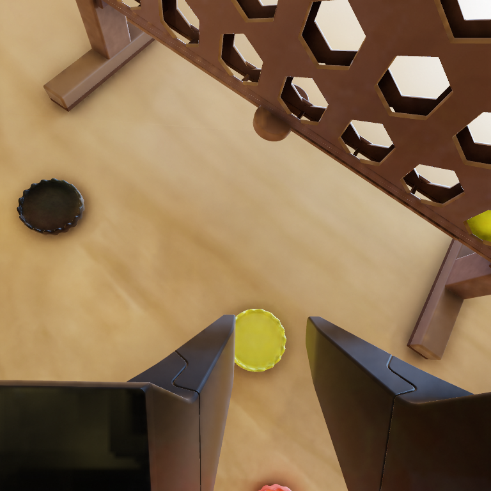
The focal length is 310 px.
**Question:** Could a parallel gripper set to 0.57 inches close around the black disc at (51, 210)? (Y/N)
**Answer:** N

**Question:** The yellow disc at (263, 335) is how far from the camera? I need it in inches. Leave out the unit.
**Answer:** 6.6

